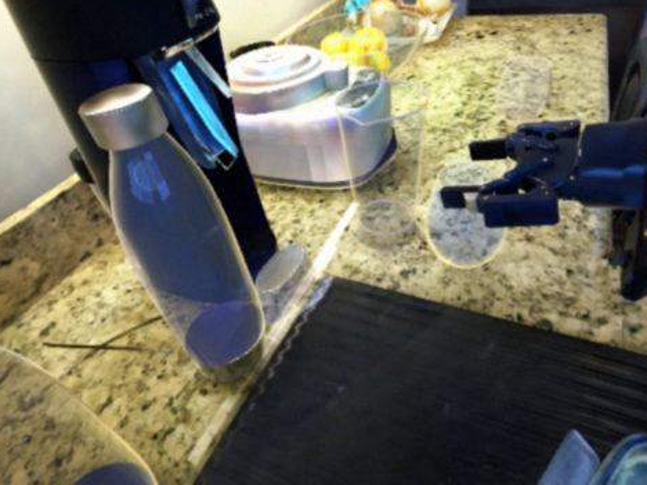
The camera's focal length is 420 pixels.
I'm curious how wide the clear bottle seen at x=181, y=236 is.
About 3.1in.
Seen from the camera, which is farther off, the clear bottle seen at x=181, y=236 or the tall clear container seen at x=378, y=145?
The tall clear container.
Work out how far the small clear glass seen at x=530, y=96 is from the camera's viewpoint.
About 26.0in.
